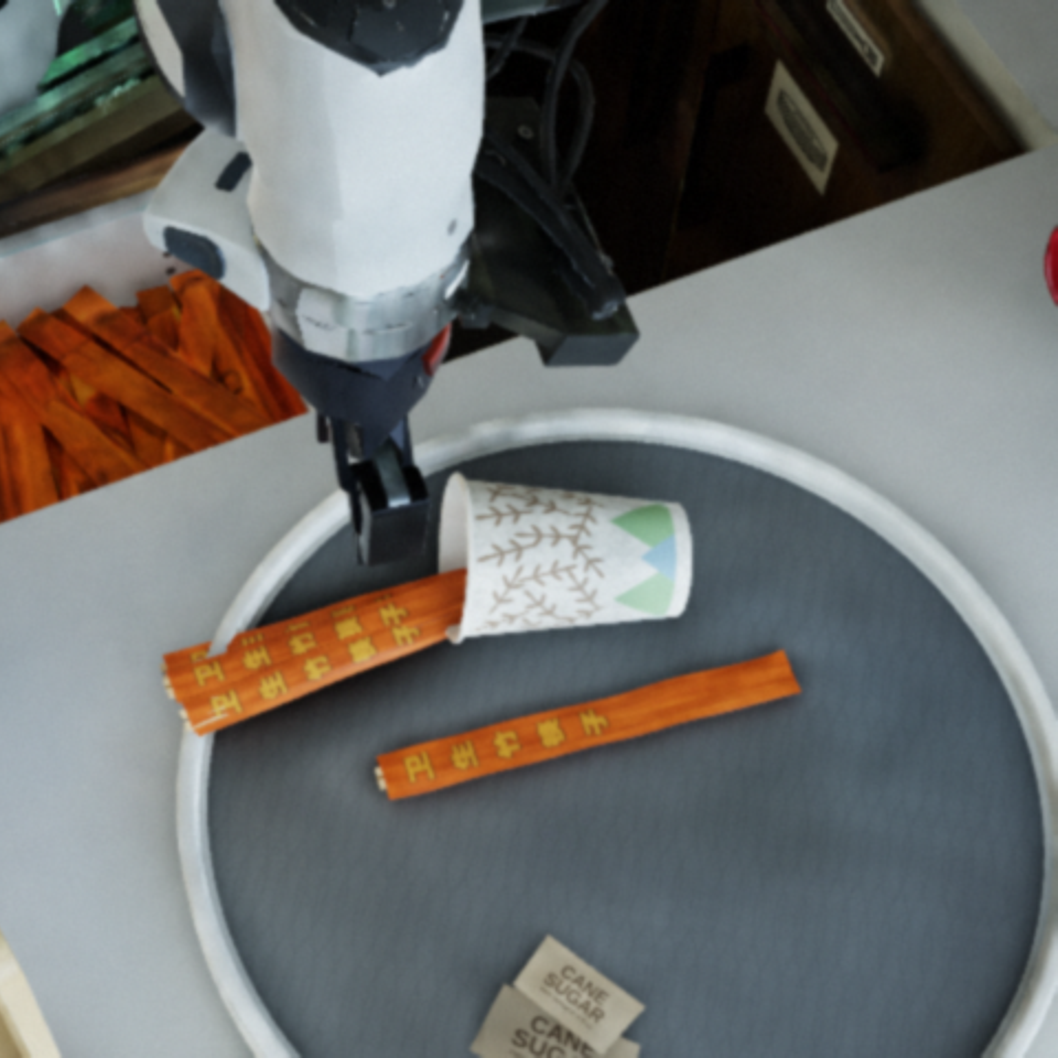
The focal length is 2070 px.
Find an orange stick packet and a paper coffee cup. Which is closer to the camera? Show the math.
Orange stick packet: pixel (170, 373), depth ≈ 137.2 cm
Paper coffee cup: pixel (554, 556), depth ≈ 105.8 cm
Depths: 105.8 < 137.2
Closer: paper coffee cup
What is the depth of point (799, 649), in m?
1.111
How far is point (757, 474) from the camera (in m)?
1.165
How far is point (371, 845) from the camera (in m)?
1.058
